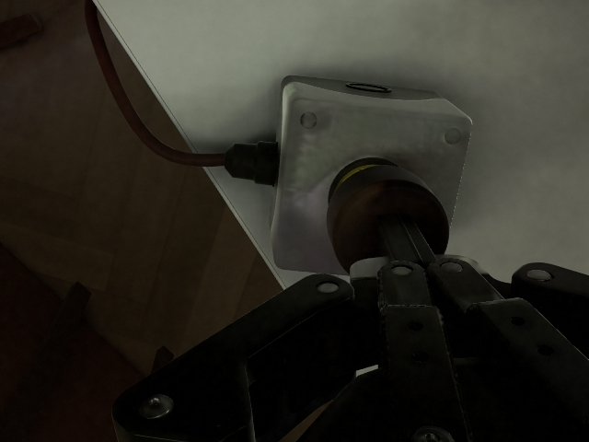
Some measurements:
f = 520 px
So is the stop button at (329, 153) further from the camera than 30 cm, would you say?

no

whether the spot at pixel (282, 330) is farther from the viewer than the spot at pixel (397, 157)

no

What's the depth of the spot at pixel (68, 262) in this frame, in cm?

106.5 cm

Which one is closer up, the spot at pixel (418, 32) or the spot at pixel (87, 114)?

the spot at pixel (418, 32)

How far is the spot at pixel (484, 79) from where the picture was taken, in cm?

25.1 cm

